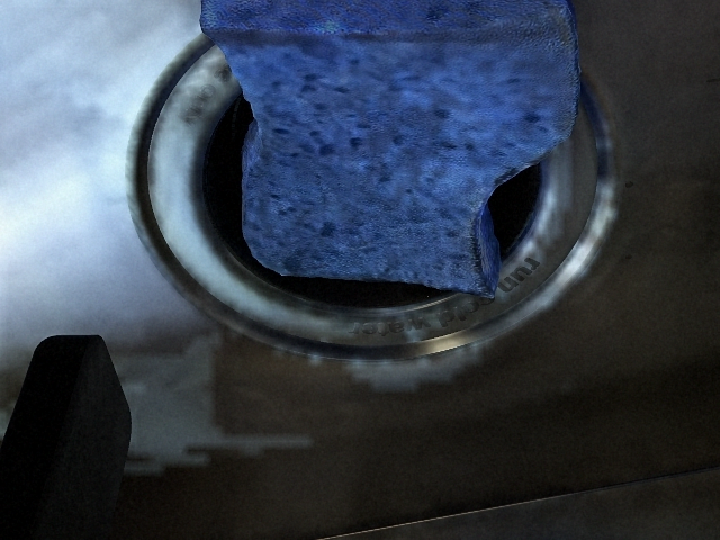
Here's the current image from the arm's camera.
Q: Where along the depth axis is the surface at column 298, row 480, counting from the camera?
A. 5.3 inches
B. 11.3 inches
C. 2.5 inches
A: B
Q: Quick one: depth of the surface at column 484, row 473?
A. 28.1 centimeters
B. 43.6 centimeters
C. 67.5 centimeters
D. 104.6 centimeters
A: A
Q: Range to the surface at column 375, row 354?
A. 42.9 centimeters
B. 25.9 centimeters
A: B
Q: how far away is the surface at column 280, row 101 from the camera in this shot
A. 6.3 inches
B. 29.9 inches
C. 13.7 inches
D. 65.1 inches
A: A
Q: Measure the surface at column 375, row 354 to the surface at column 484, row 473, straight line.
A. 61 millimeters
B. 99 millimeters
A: A
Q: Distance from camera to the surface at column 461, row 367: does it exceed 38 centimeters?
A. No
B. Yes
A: A
